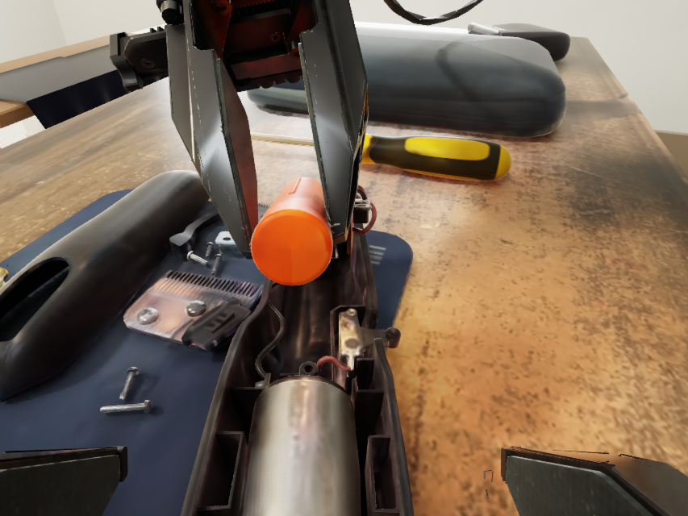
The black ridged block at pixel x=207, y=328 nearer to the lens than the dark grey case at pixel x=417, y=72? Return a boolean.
true
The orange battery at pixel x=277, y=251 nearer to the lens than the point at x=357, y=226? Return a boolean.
true
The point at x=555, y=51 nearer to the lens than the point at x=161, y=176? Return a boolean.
false
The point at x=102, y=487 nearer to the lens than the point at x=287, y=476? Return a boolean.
true
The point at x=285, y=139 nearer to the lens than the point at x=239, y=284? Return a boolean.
false
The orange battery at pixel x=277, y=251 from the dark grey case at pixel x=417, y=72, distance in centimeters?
28.4
